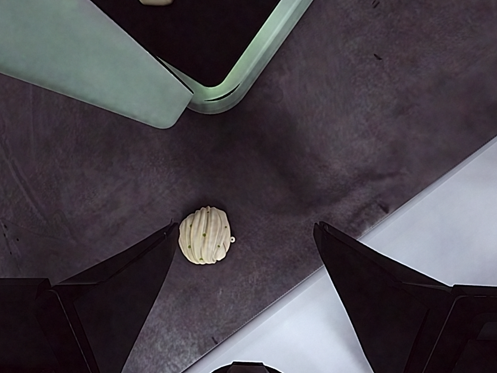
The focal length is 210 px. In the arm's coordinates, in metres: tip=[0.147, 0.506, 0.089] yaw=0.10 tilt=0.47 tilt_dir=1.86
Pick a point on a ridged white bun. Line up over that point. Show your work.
Ridged white bun: pixel (212, 241)
Going straight down, the gripper lands at: (253, 218)
Error right in the picture ≈ -0.037 m
Error up in the picture ≈ -0.019 m
Picture right, in the arm's axes = (cos(yaw), sin(yaw)) = (cos(0.10), sin(0.10)) = (0.995, 0.100)
Picture up, in the arm's axes = (-sin(yaw), cos(yaw)) = (-0.100, 0.995)
Move = error right × picture right + error up × picture up = -0.037 × (0.995, 0.100) + (-0.019) × (-0.100, 0.995) = (-0.035, -0.023) m
New position = tip + move = (0.147, 0.506) + (-0.035, -0.023) = (0.112, 0.483) m
Length of the move = √((-0.035)² + (-0.023)²) = 0.042 m
Lined up to begin with (within 0.02 m)? 0.042 ≥ 0.02, so no
